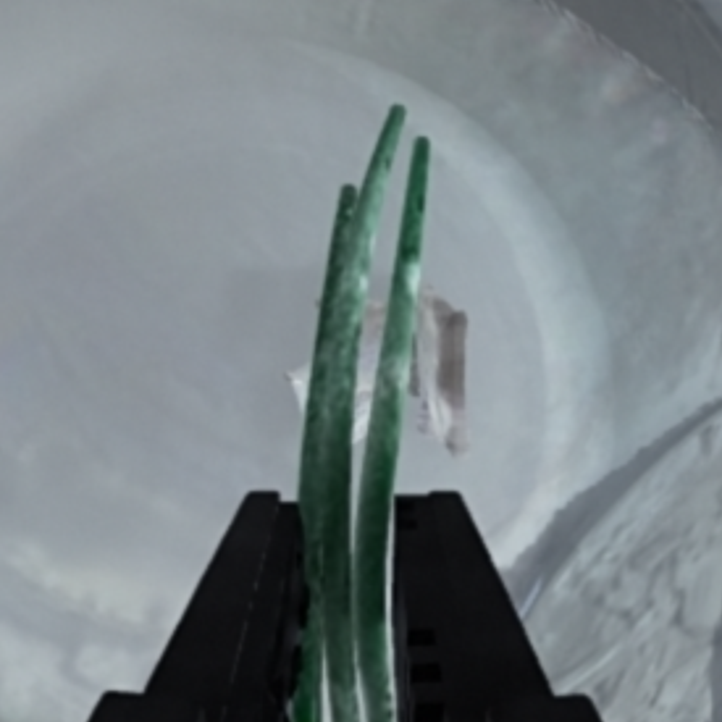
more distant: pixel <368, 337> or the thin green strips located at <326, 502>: pixel <368, 337>
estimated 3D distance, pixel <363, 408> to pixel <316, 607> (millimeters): 62
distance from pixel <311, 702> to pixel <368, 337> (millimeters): 68
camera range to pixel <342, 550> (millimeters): 70
